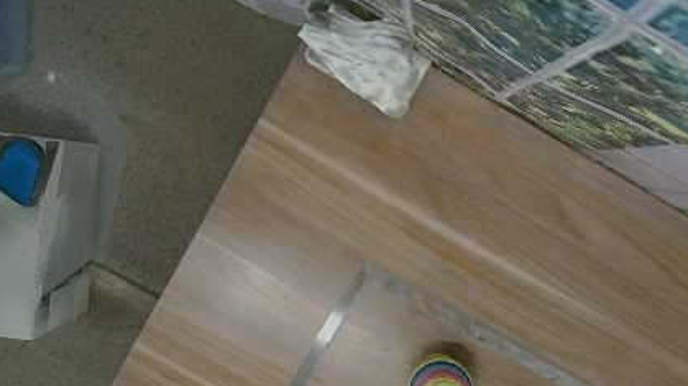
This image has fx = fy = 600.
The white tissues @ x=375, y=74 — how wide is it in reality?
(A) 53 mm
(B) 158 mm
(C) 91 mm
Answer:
(C)
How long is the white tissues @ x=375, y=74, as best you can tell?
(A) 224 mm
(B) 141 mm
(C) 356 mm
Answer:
(B)
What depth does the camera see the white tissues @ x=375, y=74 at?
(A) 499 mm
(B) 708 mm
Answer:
(B)
